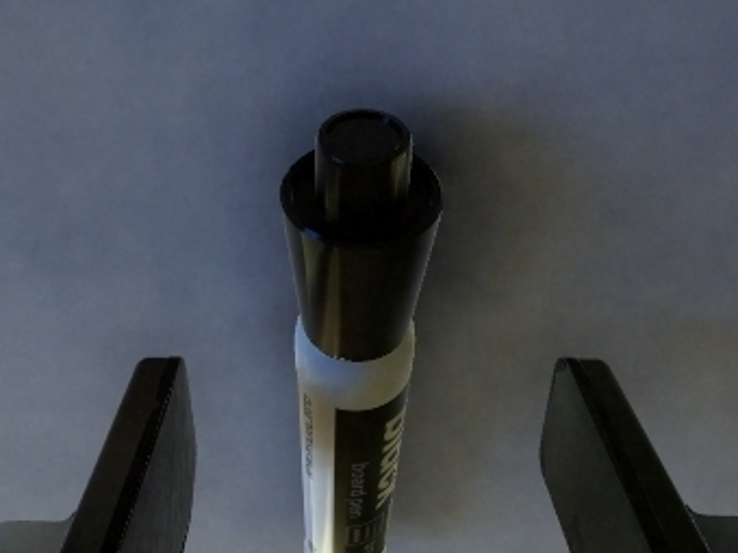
Input: Which is the more distant of pixel (276,98) and pixel (700,263)? Use a full sentence.
Output: In terms of distance to the camera, between pixel (276,98) and pixel (700,263) the larger belongs to pixel (700,263).
Input: Which is the more distant of pixel (435,55) and pixel (239,510)? Use a full sentence.
Output: In terms of distance to the camera, between pixel (435,55) and pixel (239,510) the larger belongs to pixel (239,510).
Input: Which is the more distant of pixel (554,29) and pixel (446,315)? Use a full sentence.
Output: In terms of distance to the camera, between pixel (554,29) and pixel (446,315) the larger belongs to pixel (446,315).
Input: Pixel (433,7) is how far from pixel (554,29)? Tell me briefly.
Output: The distance of pixel (554,29) from pixel (433,7) is about 0.5 inches.
Input: What's the z-distance of pixel (433,7) from the camera? Tell me briefly.
Output: The scene depth at pixel (433,7) is 2.8 inches.
Input: I need the actual distance from pixel (239,510) to pixel (446,315), not the on-screen one. Tell me briefly.
Output: The Euclidean distance from pixel (239,510) to pixel (446,315) measures 3.3 inches.
